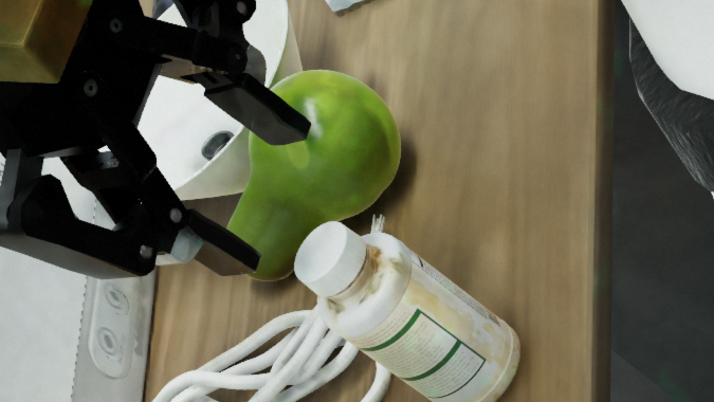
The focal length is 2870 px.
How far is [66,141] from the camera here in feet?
3.219

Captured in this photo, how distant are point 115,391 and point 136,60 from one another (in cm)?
28.9

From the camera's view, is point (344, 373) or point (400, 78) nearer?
point (344, 373)

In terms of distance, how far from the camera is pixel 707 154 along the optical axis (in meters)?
0.447

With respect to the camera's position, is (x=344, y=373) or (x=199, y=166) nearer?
(x=344, y=373)

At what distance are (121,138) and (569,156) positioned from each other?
240mm

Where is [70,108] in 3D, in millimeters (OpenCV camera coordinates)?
(-98, -32, 982)

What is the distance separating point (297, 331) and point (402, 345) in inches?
4.39

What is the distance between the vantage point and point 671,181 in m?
1.504

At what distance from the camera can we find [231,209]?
131.0 centimetres

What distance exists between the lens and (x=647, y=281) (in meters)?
1.538

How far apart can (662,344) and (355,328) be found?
1.711 ft

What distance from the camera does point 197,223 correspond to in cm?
101.4

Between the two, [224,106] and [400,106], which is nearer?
[224,106]

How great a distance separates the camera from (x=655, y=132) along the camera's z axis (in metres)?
1.484

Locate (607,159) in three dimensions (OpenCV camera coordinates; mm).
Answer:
(101, -17, 1155)

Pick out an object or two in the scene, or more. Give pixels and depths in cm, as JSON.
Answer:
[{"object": "white coiled cord", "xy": [290, 359], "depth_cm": 117.9}, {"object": "white bottle", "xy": [377, 307], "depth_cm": 106.7}]

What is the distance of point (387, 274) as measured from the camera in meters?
1.069
